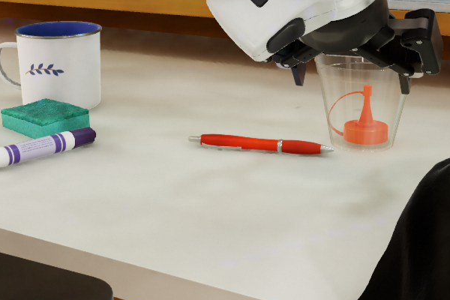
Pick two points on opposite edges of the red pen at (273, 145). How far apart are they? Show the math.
Real size ~ 13.7 cm
Edge pixels: (188, 139), (334, 150)
Size in the image = sqrt((334 - 188)**2 + (150 - 139)**2) = 146 px
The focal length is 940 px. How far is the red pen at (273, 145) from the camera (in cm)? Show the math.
Depth = focal length * real size / size in the image = 940 * 13.7 / 146 = 88.2 cm
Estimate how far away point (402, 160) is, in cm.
83.6
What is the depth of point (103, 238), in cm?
68.8
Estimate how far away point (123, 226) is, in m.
0.71
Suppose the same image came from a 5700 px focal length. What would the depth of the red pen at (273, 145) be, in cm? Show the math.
Depth = focal length * real size / size in the image = 5700 * 13.7 / 146 = 534.9 cm
